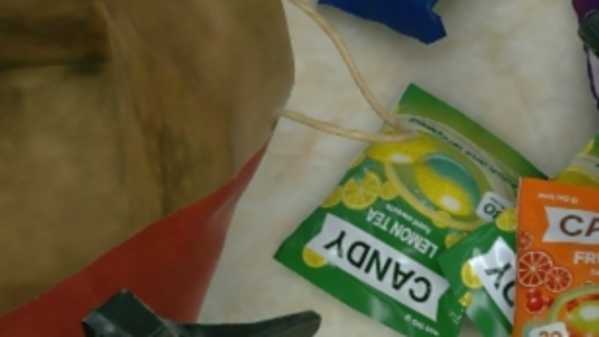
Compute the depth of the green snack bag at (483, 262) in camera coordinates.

It's 834 millimetres away.

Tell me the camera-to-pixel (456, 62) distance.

Depth: 942 millimetres.

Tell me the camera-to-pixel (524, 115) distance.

Its depth is about 919 millimetres.

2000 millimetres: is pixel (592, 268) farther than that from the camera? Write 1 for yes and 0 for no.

0

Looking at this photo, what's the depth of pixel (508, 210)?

Its depth is about 848 millimetres.

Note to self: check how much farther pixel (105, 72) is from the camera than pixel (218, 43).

Pixel (105, 72) is 194 millimetres farther back.

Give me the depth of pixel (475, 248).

Looks like 835 millimetres.

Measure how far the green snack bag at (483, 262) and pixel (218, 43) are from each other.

Around 218 millimetres, point to point.

